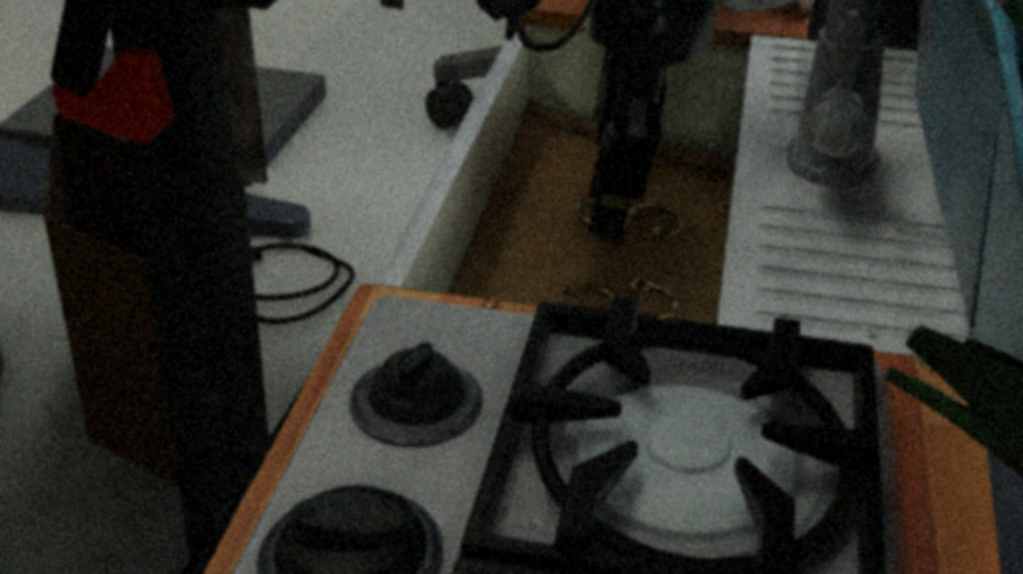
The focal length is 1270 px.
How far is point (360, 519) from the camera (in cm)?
40.6
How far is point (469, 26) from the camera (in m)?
2.25
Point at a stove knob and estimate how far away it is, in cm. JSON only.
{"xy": [376, 559], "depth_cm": 40.2}
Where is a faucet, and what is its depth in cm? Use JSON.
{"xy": [849, 126], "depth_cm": 61.0}
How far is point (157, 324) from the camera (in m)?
1.00
